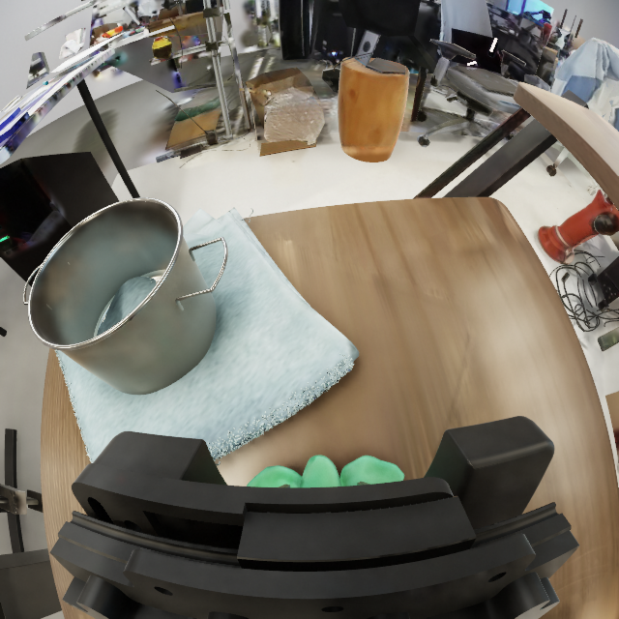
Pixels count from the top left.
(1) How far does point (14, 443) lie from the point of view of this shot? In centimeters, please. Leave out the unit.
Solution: 69.9
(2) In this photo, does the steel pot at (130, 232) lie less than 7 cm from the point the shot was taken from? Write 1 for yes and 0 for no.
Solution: 0
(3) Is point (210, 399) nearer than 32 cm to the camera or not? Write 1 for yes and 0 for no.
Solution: 1
